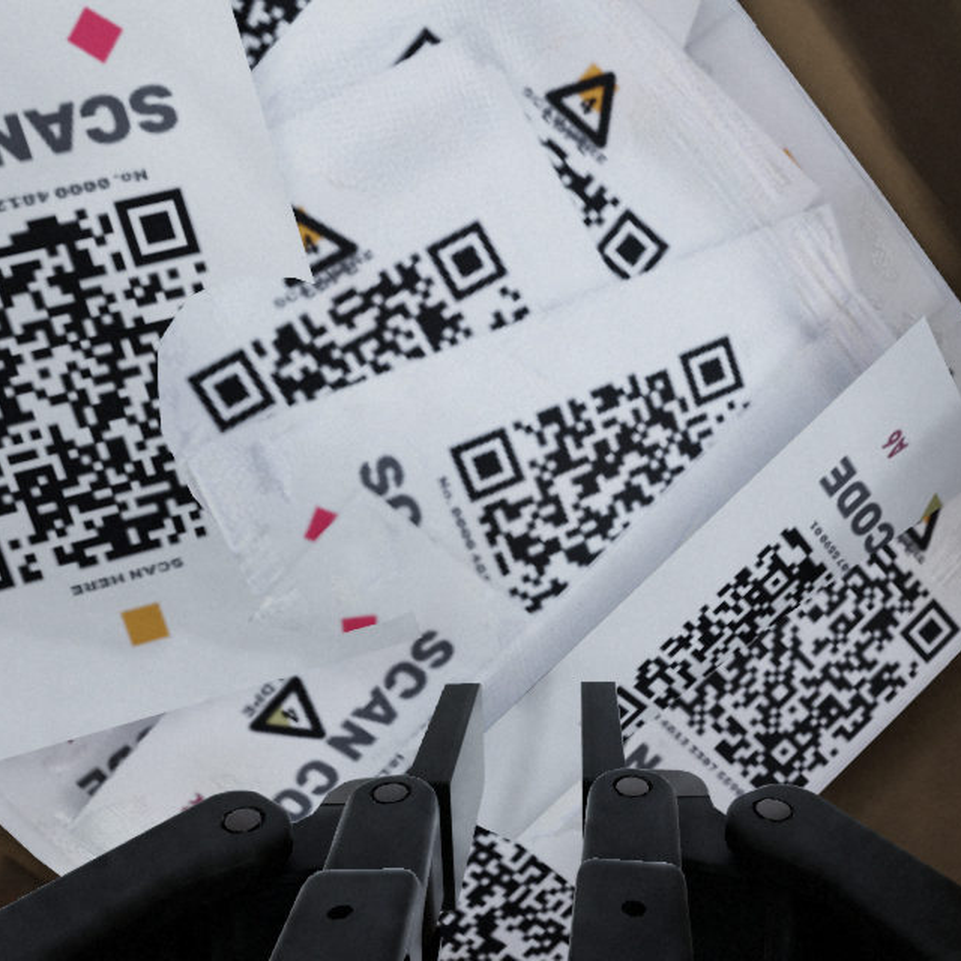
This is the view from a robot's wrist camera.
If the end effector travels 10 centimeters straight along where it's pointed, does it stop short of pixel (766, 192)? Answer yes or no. no
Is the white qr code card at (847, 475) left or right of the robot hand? right
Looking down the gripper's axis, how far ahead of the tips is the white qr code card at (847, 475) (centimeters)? around 3.6 centimeters
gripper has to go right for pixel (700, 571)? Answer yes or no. yes
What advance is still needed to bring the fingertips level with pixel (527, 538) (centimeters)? around 2.7 centimeters
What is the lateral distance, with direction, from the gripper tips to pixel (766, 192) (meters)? right: 0.051 meters
